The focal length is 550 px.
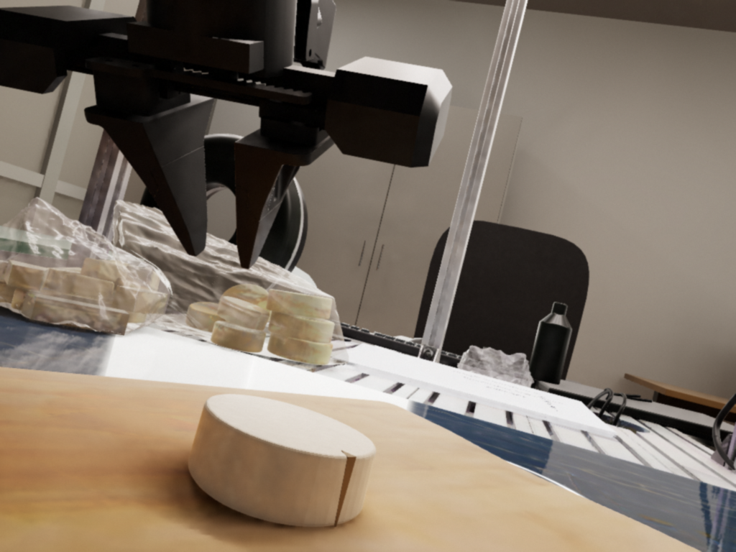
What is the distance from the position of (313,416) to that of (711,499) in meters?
0.355

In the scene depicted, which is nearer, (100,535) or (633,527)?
(100,535)

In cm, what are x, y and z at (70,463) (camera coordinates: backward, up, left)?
(-16.1, -5.5, 8.7)

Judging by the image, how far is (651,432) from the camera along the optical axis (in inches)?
28.55

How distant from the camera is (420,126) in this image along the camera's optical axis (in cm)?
19.1

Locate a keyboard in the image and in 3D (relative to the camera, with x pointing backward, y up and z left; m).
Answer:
(346,329), at (-0.956, -0.093, 0.038)

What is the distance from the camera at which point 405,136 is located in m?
0.193

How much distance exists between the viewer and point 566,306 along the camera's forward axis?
3.138ft

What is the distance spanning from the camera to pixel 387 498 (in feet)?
0.641

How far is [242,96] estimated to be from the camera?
0.228m

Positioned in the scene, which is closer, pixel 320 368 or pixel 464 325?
pixel 320 368

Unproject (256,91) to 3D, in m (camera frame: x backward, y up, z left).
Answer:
(-0.212, 0.071, 0.043)

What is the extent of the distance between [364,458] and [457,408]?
1.277 feet

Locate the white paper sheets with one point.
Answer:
(477,387)

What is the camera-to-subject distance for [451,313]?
5.470 ft

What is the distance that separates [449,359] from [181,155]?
77.2 cm

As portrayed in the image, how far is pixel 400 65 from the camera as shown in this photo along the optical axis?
224mm

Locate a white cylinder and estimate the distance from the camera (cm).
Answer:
(290,486), 15.6 cm

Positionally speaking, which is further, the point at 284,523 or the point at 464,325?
the point at 464,325

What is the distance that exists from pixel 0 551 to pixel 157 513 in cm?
3.8
